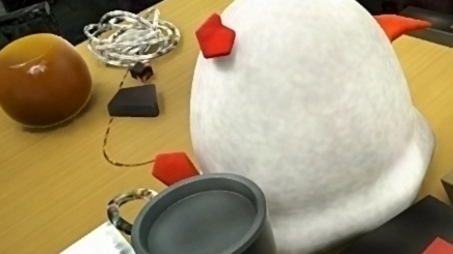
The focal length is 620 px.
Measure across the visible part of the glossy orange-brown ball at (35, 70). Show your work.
Real size ≈ 11.4 cm
Edge pixels: (20, 38), (61, 122)
Size in the image = √((61 - 20)² + (122 - 38)²) = 93 px
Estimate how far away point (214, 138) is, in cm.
41.6
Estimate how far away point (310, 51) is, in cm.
37.8
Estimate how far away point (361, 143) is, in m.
0.41
